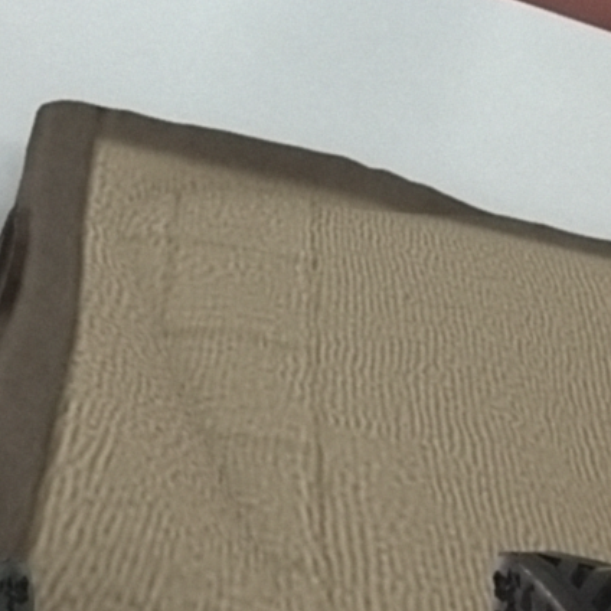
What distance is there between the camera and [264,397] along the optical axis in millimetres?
236

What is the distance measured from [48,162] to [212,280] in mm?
51

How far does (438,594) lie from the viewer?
0.208 meters

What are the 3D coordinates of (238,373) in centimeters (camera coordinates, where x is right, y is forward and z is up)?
(-1.4, 24.0, -1.5)

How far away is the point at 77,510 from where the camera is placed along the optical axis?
0.612 ft

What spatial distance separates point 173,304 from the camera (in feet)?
0.827

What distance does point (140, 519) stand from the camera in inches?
7.56

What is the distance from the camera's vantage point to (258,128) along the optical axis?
35.8 cm

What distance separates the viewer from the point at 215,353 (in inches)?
9.57

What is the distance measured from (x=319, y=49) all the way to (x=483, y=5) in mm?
105

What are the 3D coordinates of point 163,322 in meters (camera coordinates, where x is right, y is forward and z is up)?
(-0.032, 0.248, -0.004)

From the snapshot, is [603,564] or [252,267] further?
[252,267]

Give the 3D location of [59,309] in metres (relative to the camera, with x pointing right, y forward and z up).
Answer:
(-0.050, 0.227, -0.001)

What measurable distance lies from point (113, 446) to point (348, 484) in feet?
0.161

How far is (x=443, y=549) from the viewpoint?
8.49 inches

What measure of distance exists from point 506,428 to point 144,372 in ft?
0.263

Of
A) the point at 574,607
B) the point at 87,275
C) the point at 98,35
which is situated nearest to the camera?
the point at 574,607

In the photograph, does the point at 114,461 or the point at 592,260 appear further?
the point at 592,260

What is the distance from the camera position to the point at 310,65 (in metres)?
0.398

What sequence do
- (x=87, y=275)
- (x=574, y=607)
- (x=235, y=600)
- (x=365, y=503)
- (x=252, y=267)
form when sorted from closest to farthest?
(x=574, y=607)
(x=235, y=600)
(x=365, y=503)
(x=87, y=275)
(x=252, y=267)

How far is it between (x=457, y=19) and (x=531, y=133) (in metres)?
0.080

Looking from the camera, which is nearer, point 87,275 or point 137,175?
point 87,275

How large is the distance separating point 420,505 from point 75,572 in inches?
2.85
